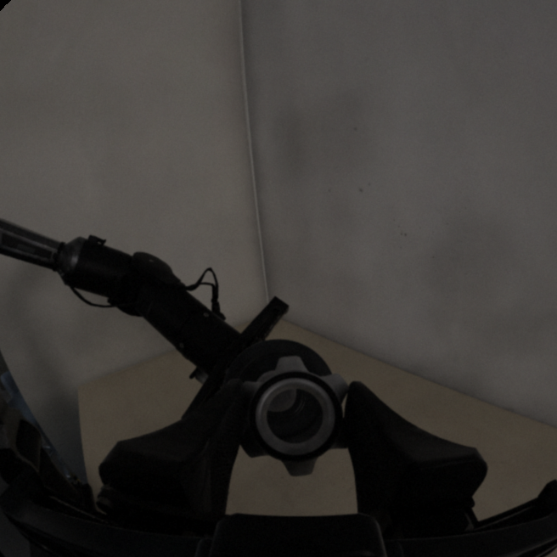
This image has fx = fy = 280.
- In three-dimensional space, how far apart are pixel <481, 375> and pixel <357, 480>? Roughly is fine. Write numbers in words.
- twenty-one inches
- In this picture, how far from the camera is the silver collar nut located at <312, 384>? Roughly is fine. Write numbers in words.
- four inches
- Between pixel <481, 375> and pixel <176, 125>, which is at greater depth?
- pixel <176, 125>
